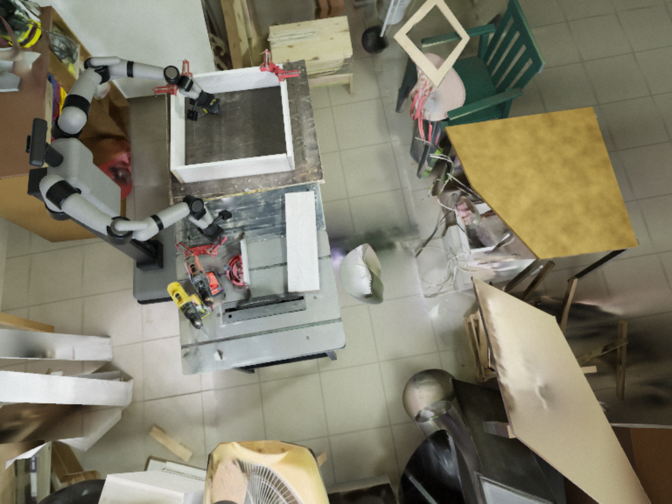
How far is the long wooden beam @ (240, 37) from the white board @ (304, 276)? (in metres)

around 2.01m

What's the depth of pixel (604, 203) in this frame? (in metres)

around 2.20m

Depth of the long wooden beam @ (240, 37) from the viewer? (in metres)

around 3.24m

